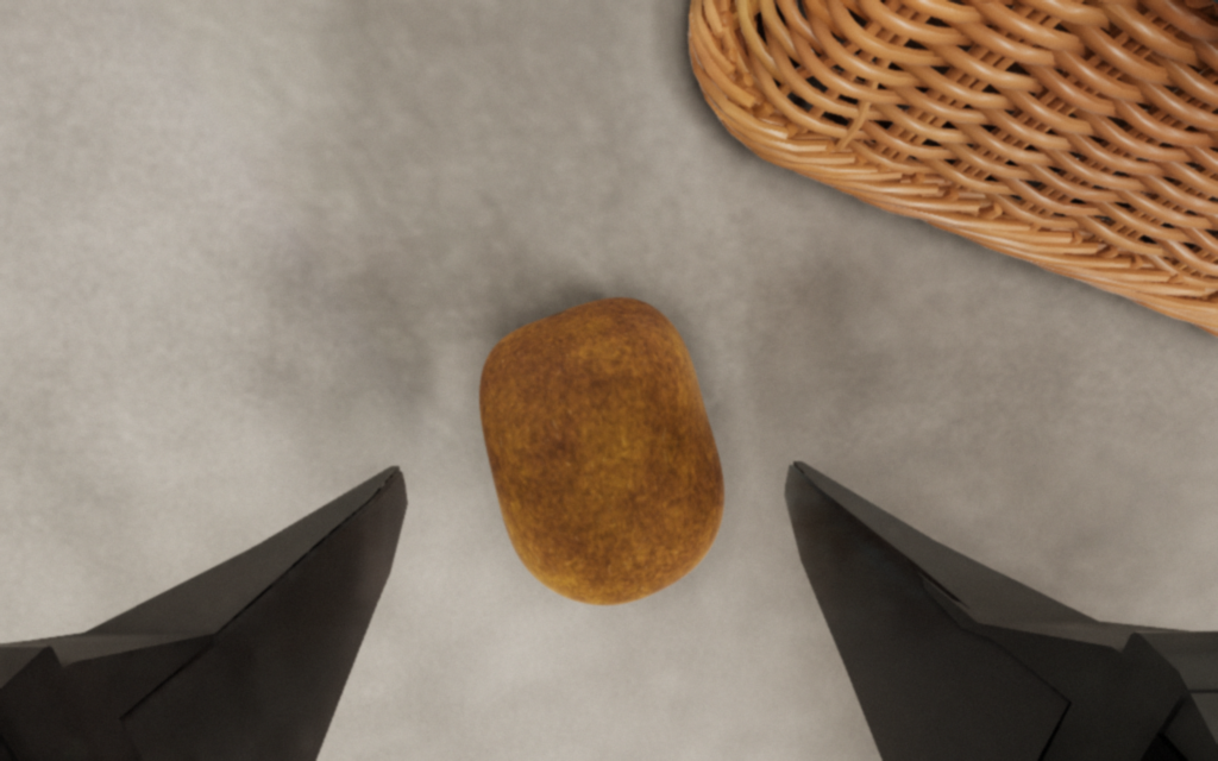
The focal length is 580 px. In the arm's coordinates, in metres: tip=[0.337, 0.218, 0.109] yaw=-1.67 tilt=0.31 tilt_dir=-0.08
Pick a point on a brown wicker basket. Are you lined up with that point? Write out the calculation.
Brown wicker basket: at (724, 49)
Going straight down, the gripper lands at: (597, 451)
Offset right in the picture ~ 0.032 m
Offset up in the picture ~ 0.106 m
Picture right, in the arm's axes = (cos(yaw), sin(yaw)) = (cos(-1.67), sin(-1.67)) = (-0.099, -0.995)
Picture up, in the arm's axes = (-sin(yaw), cos(yaw)) = (0.995, -0.099)
Move = offset right * picture right + offset up * picture up = 0.032 * (-0.099, -0.995) + 0.106 * (0.995, -0.099) = (0.102, -0.042) m
Goal = tip + move = (0.337, 0.218) + (0.102, -0.042) = (0.439, 0.176) m
Distance to move = sqrt(0.102**2 + (-0.042)**2) = 0.110 m
Lined up (within 0.02 m)? 0.110 >= 0.02, so no
